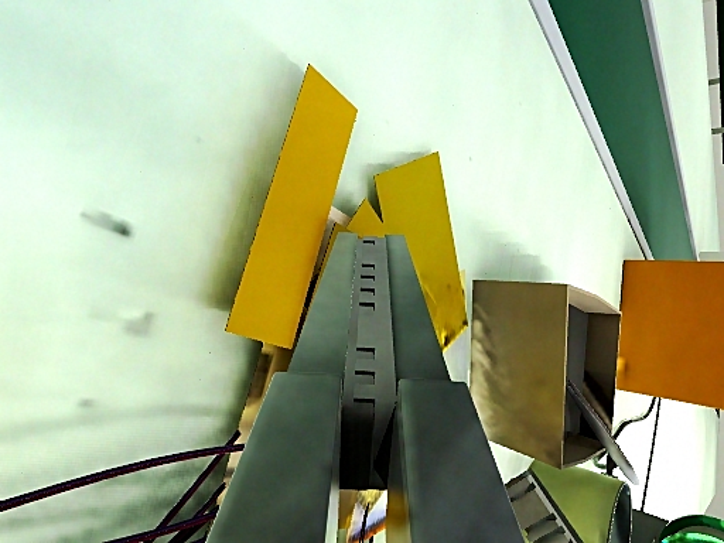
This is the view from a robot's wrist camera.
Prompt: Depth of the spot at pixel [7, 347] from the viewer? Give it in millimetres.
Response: 97 millimetres.

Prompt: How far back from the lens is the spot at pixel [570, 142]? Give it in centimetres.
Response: The camera is 39.1 centimetres from the spot at pixel [570, 142].

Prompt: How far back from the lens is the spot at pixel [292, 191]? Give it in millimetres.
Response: The depth is 134 millimetres.

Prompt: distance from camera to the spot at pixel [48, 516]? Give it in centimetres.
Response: The camera is 10.4 centimetres from the spot at pixel [48, 516].

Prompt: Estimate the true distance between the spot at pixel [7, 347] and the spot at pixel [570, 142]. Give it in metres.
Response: Close to 0.416 metres.

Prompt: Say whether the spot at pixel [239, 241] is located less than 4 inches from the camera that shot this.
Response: no

